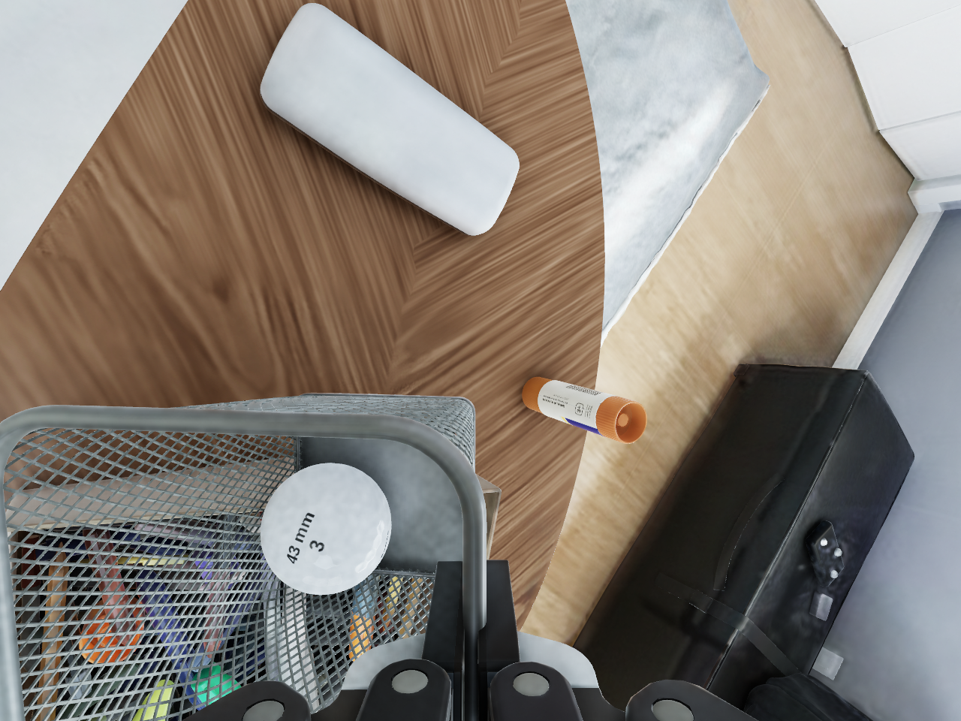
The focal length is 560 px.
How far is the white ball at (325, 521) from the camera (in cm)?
17.5
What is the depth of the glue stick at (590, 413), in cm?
35.5
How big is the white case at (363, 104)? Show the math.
True size ≈ 14.9 cm
Edge pixels: (277, 45), (506, 202)
Size in the image = √((506 - 277)² + (202 - 45)²) = 278 px
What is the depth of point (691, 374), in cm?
189.1
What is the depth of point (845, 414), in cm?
159.0
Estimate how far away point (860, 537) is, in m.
1.662
